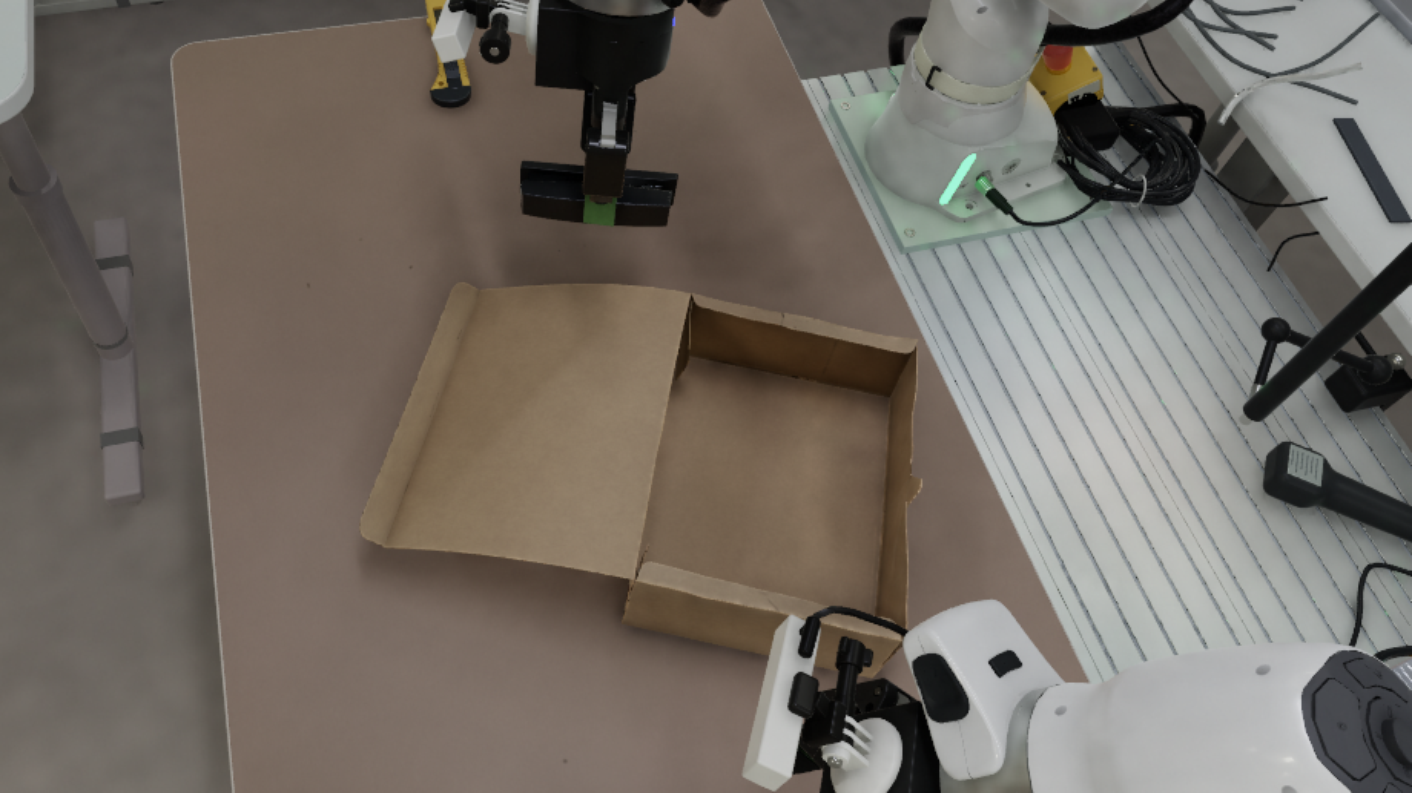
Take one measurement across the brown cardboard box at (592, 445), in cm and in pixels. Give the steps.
True size: about 38.8 cm
Edge pixels: (405, 407), (906, 510)
Size in the image = sqrt((906 - 405)^2 + (510 - 407)^2) = 511 px
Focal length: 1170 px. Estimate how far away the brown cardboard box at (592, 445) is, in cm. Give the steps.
Depth = focal length * true size / size in the image = 1170 * 38.8 / 511 = 88.8 cm
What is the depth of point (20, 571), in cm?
170.8
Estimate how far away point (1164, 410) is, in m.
1.161
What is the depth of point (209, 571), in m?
1.735
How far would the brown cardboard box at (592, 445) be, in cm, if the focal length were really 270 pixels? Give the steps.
Depth = focal length * true size / size in the image = 270 * 38.8 / 511 = 20.5 cm
